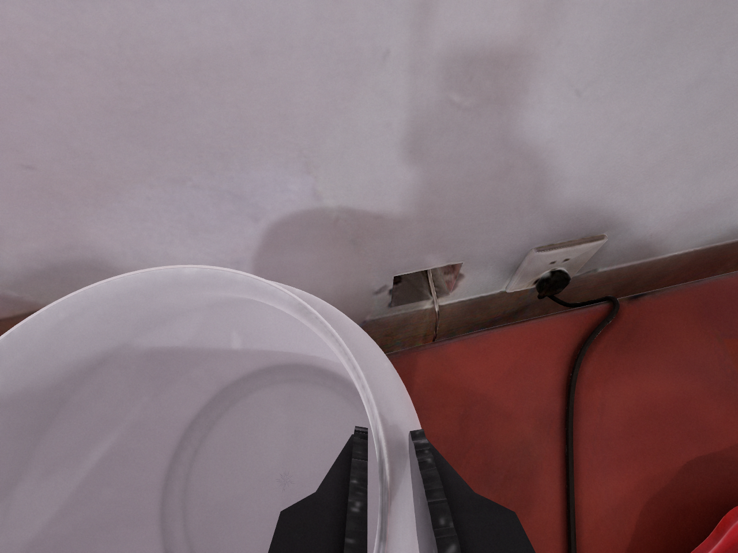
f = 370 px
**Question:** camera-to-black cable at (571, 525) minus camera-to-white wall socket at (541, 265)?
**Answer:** -131mm

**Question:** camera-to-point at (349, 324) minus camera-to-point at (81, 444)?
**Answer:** -29mm

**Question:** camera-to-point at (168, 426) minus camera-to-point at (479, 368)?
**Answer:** -125mm

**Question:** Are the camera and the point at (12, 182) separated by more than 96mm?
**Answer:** Yep

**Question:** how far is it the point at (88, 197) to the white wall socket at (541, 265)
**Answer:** 397mm

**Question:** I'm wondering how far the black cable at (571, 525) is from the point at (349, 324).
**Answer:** 272mm

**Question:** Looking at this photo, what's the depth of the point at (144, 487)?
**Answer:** 189mm

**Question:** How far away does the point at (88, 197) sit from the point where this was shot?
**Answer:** 204mm

